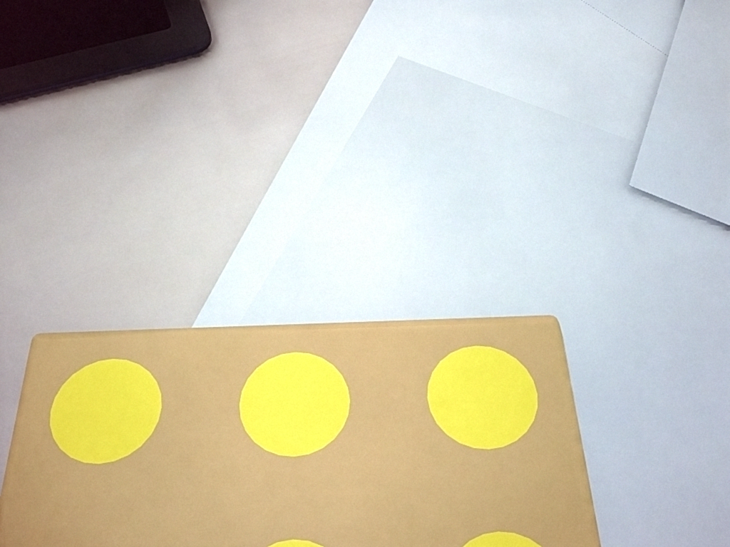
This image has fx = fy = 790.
> how far away is pixel (199, 342) from the camera in this shot
Measure in millimetres.
84
> Is pixel (567, 246) or pixel (515, 391) the nearer one?
pixel (515, 391)
> What's the range from the camera to pixel (469, 214)? Measure in millimetres.
234
> Which is farther from the spot the photo was taken from, pixel (636, 417) or pixel (611, 111)?
pixel (611, 111)
> Judging from the image, how far is pixel (515, 391) from pixel (469, 214)? Measure in millimetres.
157
> How long would a straight line from pixel (611, 111) to pixel (199, 342) be? Measure in millimetres.
205
> Find the distance between pixel (455, 172) and the camera. Measure in millimetres.
242
